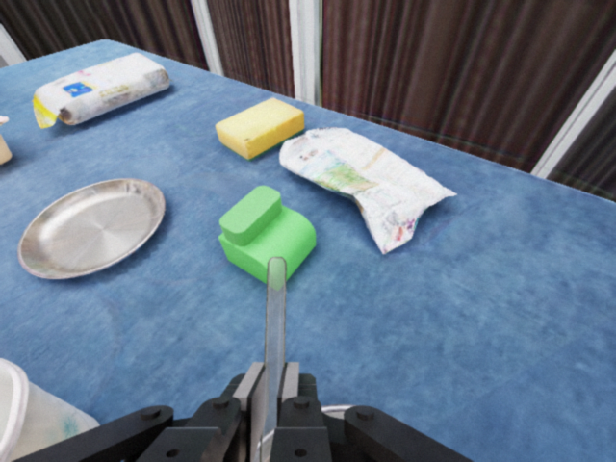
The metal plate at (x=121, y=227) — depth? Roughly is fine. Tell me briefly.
Its depth is about 12 inches.

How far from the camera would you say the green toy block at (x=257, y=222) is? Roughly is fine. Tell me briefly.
About 9 inches from the camera.

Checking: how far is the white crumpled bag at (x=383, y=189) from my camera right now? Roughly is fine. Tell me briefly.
11 inches.

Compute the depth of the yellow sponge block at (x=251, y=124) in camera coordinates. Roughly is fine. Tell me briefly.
The yellow sponge block at (x=251, y=124) sits about 15 inches away.

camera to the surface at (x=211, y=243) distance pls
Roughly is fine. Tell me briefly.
11 inches.

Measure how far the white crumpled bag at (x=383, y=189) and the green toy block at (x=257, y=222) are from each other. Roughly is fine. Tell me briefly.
That's roughly 5 inches.

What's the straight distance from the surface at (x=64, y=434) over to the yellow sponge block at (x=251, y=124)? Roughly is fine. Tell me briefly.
Just about 14 inches.

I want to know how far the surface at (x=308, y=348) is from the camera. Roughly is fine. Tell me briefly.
9 inches or so.

